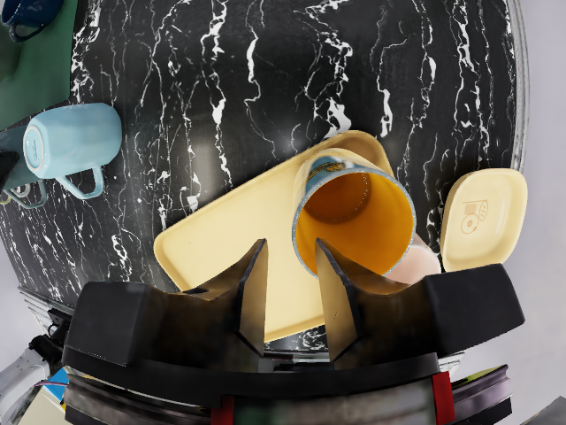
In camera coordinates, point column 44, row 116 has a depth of 148 mm.
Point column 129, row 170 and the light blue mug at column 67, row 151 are 99 mm apart.
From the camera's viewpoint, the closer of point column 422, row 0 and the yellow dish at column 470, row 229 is point column 422, row 0.
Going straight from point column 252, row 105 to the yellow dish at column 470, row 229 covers 316 mm.
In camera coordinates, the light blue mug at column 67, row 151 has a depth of 172 mm.
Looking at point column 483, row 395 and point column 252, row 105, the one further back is point column 252, row 105.
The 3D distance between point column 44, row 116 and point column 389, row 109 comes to 358 mm.
